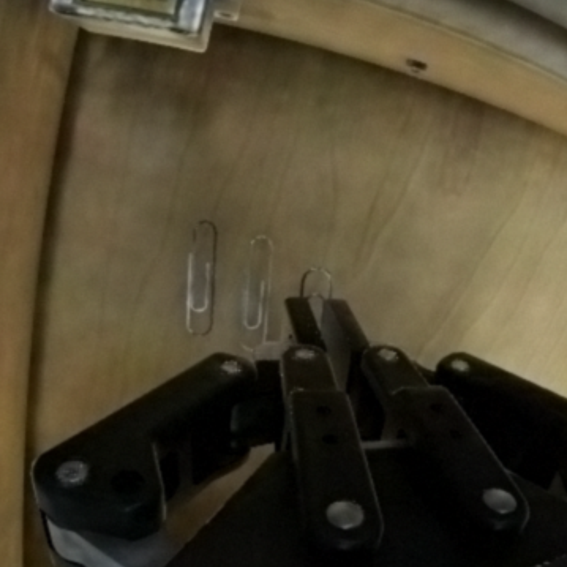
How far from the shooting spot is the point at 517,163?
205 mm

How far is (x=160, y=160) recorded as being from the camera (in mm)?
187

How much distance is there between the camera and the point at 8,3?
0.10 meters

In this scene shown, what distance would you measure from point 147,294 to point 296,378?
107mm

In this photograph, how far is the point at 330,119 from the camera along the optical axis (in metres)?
0.19

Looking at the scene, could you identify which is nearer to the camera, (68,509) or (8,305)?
(68,509)

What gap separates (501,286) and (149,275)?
152 millimetres

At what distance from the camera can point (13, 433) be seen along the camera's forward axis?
19.8 centimetres

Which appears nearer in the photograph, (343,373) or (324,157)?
(343,373)

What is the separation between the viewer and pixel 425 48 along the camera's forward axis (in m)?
0.13

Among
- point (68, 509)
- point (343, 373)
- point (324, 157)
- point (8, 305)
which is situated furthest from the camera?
point (324, 157)

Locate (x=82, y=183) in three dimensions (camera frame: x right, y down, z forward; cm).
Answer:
(-7.5, -3.8, 18.6)

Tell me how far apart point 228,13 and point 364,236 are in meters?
0.10

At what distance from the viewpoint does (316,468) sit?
8.2cm

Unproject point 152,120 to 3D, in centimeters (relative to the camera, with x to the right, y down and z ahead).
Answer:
(-4.7, -6.0, 18.2)

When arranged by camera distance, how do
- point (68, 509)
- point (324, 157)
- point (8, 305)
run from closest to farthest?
point (68, 509)
point (8, 305)
point (324, 157)

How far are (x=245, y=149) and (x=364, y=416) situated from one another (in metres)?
0.11

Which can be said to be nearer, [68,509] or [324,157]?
[68,509]

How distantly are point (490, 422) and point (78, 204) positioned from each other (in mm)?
160

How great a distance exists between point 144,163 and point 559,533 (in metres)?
0.17

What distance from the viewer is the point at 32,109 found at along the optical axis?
144mm

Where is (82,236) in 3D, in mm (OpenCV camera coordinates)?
(-77, -18, 193)

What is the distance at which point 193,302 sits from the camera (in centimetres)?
20.8
